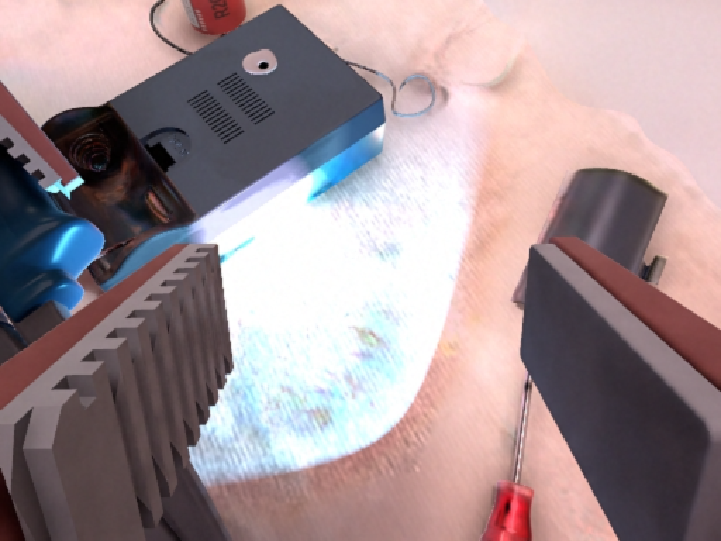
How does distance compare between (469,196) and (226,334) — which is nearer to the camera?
(226,334)

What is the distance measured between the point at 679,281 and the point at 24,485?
22.1 centimetres

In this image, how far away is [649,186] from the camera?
20.2cm

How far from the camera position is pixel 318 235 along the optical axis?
0.213 meters

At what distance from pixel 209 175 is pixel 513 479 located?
0.149 metres

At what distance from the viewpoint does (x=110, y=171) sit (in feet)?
0.738

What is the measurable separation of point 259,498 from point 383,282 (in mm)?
90

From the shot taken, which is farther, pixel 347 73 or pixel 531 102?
pixel 531 102

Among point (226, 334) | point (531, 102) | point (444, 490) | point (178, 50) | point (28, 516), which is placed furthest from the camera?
point (178, 50)

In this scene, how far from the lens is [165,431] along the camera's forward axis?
5.2cm

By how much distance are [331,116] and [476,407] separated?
122mm

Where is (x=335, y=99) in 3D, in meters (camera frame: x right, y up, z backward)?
(-0.010, 0.068, -0.199)

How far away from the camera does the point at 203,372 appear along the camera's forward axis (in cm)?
6.4

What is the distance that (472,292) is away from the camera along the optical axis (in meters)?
0.200

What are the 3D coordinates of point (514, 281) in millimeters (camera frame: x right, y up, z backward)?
(61, -4, -201)

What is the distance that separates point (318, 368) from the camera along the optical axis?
0.621 ft

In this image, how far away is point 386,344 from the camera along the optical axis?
192 millimetres
